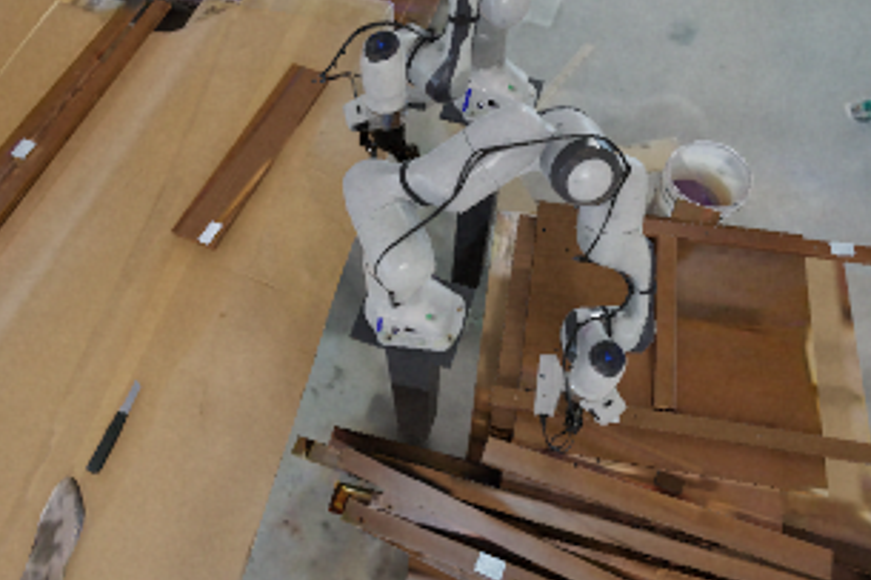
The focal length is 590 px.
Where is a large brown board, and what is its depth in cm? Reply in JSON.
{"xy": [743, 321], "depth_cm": 153.4}
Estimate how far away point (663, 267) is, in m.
1.581
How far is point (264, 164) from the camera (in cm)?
148.3
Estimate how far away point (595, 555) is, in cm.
132.3
